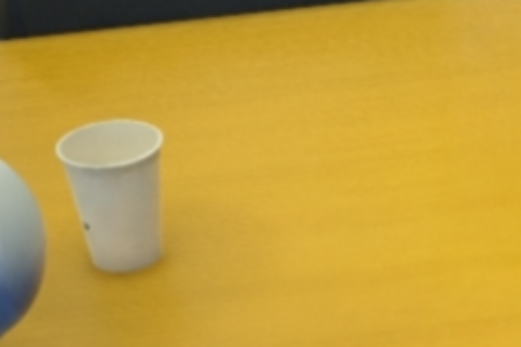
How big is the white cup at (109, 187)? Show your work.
Actual span ≈ 12.9 cm
Edge pixels: (109, 121), (109, 271)
Span in the image = 271 - 121 = 150 px
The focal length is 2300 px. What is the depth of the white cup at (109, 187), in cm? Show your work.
Distance = focal length * actual span / span in the image = 2300 * 12.9 / 150 = 197.8 cm
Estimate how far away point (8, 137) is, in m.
2.201
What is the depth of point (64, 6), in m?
2.446
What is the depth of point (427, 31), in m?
2.360
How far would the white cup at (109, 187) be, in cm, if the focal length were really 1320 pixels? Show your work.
Distance = focal length * actual span / span in the image = 1320 * 12.9 / 150 = 113.5 cm
